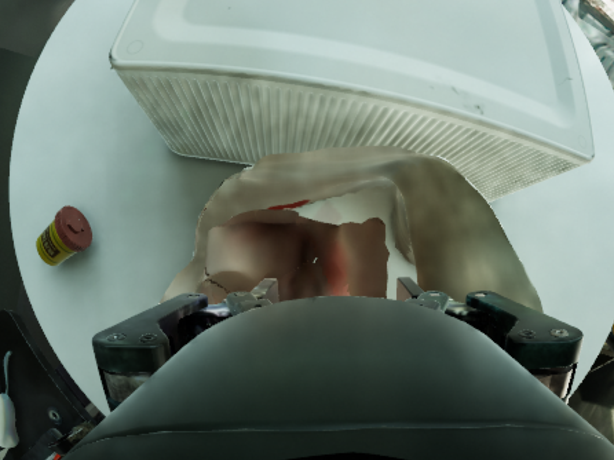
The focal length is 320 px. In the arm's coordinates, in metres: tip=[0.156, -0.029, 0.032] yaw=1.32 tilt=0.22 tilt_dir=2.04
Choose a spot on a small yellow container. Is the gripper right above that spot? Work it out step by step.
Small yellow container: at (66, 221)
Spot straight below the gripper: (328, 288)
Offset right in the image ≈ -0.245 m
Offset up in the image ≈ 0.045 m
Image right, in the arm's axes = (cos(yaw), sin(yaw)) = (cos(1.32), sin(1.32)) = (0.248, 0.969)
Image up, in the arm's axes = (-sin(yaw), cos(yaw)) = (-0.969, 0.248)
Move = offset right × image right + offset up × image up = -0.245 × (0.248, 0.969) + 0.045 × (-0.969, 0.248) = (-0.104, -0.226) m
Goal = tip + move = (0.156, -0.029) + (-0.104, -0.226) = (0.052, -0.255) m
Distance to move = √((-0.104)² + (-0.226)²) = 0.249 m
Lined up (within 0.02 m)? 0.249 ≥ 0.02, so no
